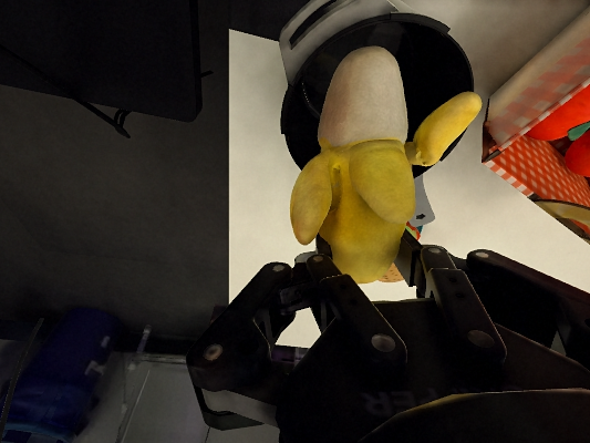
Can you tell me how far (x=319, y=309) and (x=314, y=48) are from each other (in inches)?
5.18

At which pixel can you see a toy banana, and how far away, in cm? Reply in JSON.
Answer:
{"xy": [369, 152], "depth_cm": 12.7}

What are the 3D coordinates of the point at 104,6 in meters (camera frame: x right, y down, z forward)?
(-0.171, -0.194, 0.251)

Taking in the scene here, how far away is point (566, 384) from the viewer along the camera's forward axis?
6.4 centimetres

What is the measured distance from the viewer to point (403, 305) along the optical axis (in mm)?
96

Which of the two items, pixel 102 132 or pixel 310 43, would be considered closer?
pixel 310 43

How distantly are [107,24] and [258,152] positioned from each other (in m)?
0.18

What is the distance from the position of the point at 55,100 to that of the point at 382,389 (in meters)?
1.43

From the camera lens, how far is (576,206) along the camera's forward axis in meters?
0.16

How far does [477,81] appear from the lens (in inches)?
8.85

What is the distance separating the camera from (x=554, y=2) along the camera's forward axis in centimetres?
18.7

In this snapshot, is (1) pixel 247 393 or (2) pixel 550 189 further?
(2) pixel 550 189

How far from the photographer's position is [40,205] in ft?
4.76

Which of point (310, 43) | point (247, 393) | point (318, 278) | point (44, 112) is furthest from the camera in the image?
point (44, 112)

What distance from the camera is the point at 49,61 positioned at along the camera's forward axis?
286 mm

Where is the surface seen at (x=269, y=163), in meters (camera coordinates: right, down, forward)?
(-0.027, -0.062, 0.293)

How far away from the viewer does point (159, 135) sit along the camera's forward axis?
112.8 centimetres

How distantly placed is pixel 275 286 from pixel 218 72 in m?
1.02
